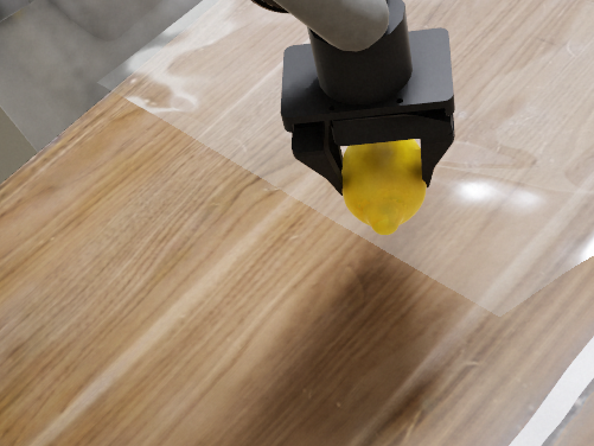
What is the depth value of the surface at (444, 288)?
81.8 centimetres

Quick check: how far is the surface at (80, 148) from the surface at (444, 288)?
34.0 centimetres

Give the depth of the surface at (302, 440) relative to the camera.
75.7 centimetres

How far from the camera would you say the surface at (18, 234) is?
92.1 centimetres

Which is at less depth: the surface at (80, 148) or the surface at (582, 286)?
the surface at (582, 286)

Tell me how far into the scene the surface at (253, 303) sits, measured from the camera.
83.7 centimetres

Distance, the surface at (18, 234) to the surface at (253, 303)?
21.3 centimetres

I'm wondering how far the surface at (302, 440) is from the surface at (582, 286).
21.5 centimetres

